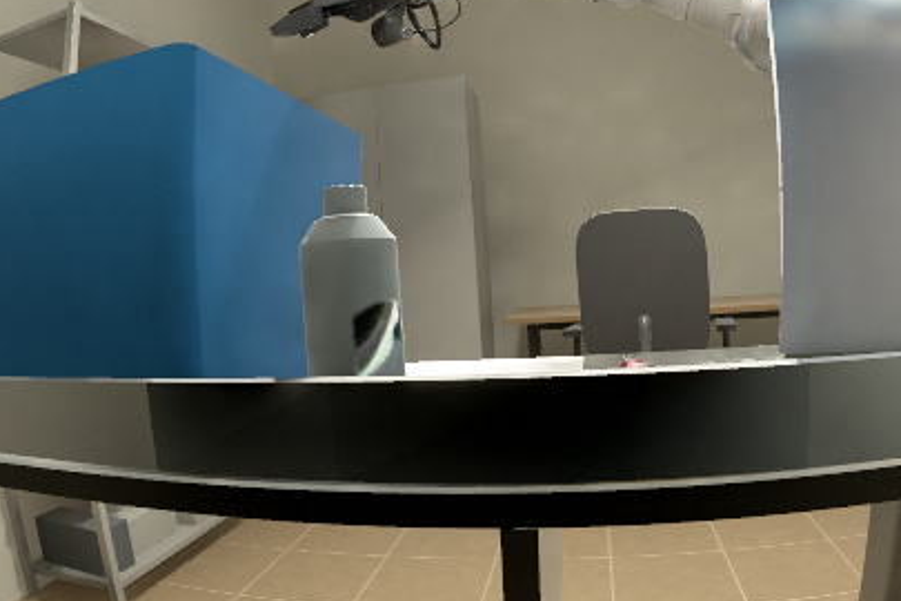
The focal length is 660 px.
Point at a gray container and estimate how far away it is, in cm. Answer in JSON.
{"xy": [345, 257], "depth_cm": 37.9}
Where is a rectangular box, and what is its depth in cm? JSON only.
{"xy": [899, 237], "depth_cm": 27.0}
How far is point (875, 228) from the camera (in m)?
0.273
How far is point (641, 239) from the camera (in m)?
2.168
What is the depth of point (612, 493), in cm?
28.5
